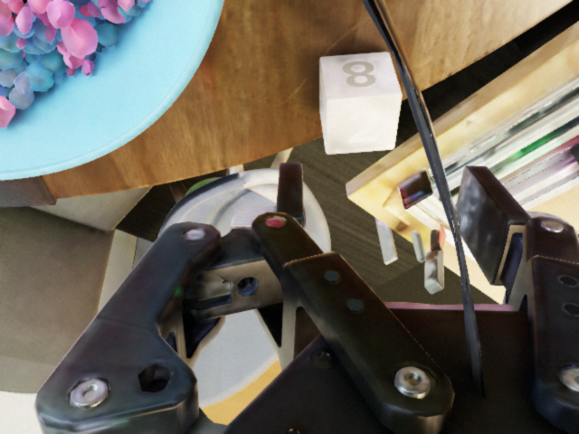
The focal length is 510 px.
Input: Is pixel (x=426, y=212) further away from the camera than pixel (x=25, y=403)? Write 1 for yes and 0 for no.
Output: 0
Input: Camera-to-block at (x=374, y=93) range? Give it in mm.
Output: The block at (x=374, y=93) sits 195 mm from the camera.
Input: 130 mm: is pixel (x=452, y=4) farther than that from the camera? Write 1 for yes and 0 for no.
Output: 1
Input: For this image, determine the depth of pixel (x=332, y=63). Give it in mm.
Output: The distance between the lens and pixel (x=332, y=63) is 209 mm.
Input: Find the depth of pixel (x=205, y=176). Give it in mm.
Output: Pixel (x=205, y=176) sits 1786 mm from the camera.
Input: What depth does the camera see pixel (x=453, y=379) at? Give it in mm.
Output: The range from the camera to pixel (x=453, y=379) is 84 mm.
Input: Guess how far pixel (x=302, y=55) is from the lens. Give it in mm.
Output: The camera's distance to pixel (x=302, y=55) comes out to 213 mm.
